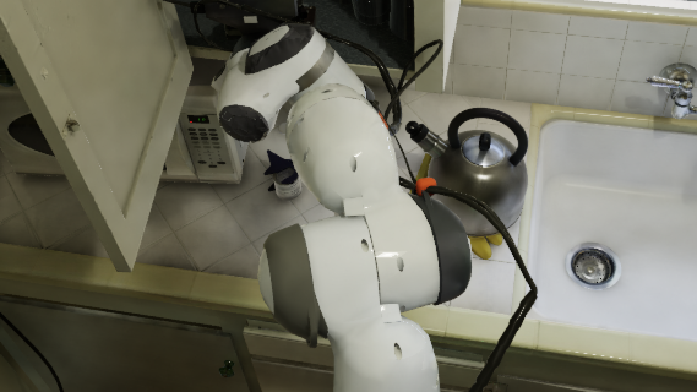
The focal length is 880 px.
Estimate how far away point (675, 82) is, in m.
1.631
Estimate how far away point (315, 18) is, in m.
1.401
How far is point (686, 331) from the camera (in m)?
1.707
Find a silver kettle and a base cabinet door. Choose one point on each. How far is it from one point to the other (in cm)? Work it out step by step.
Silver kettle: pixel (447, 163), depth ≈ 159.3 cm
Base cabinet door: pixel (92, 365), depth ≈ 193.5 cm
Gap across the image ≈ 88.3 cm
Depth gap = 193.5 − 159.3 = 34.2 cm
Distance = √(gap across the image² + depth gap²) = √(88.3² + 34.2²) = 94.7 cm
